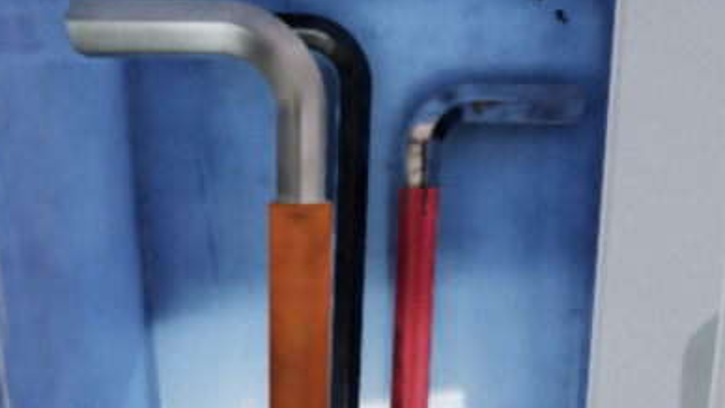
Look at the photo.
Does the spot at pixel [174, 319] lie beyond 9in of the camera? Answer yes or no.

No

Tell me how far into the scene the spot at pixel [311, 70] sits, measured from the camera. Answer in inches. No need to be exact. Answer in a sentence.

The z-distance from the camera to the spot at pixel [311, 70] is 3in.

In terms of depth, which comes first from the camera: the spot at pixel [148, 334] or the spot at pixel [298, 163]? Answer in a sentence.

Out of the spot at pixel [148, 334] and the spot at pixel [298, 163], closest to the camera is the spot at pixel [298, 163].

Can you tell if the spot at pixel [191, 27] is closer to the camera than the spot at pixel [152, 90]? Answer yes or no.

Yes

